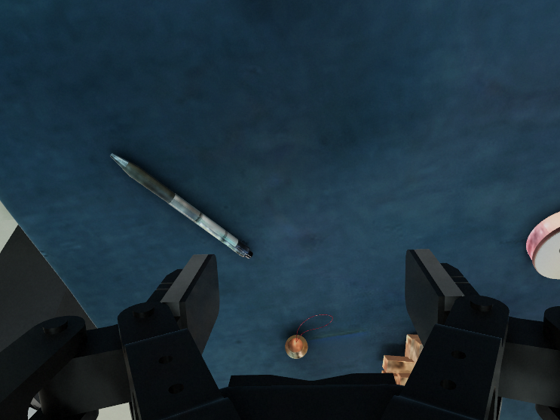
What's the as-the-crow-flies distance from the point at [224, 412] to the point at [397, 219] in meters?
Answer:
0.338
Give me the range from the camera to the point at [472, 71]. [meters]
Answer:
0.298
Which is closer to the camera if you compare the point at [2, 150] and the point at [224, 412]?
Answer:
point at [224, 412]
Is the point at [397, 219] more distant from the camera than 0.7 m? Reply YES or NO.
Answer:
NO
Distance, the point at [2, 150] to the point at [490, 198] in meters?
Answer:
0.380
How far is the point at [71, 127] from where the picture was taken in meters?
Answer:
0.317
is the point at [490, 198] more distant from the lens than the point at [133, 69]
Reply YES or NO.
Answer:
YES
